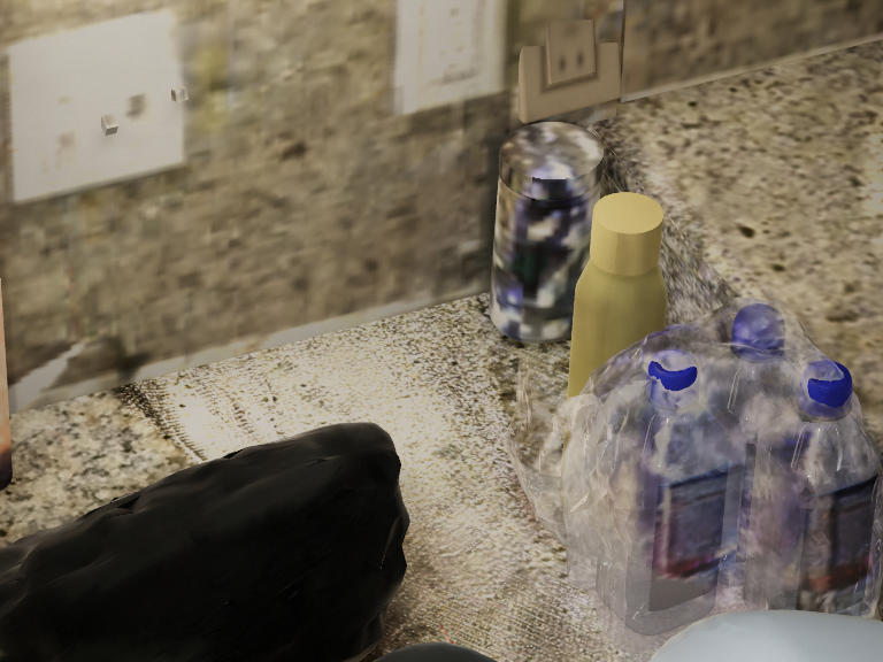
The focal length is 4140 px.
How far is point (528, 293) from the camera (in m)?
2.68
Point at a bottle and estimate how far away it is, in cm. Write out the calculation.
Pixel: (828, 391)
Endpoints: (815, 400), (850, 373)
Size in the image = √((850 - 815)² + (400 - 373)²) = 44 px
Actual size ≈ 2.7 cm
Depth = focal length × actual size / size in the image = 4140 × 2.7 / 44 = 254.0 cm
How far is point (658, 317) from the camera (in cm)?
246.2
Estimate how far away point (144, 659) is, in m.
2.34
